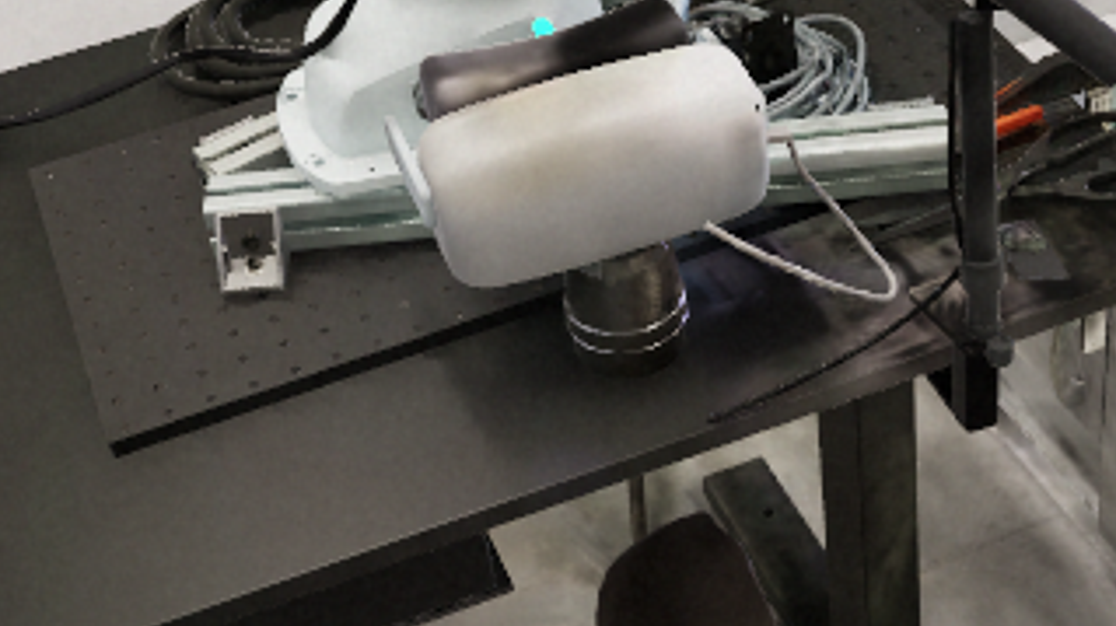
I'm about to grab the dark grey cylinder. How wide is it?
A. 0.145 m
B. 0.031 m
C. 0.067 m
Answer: C
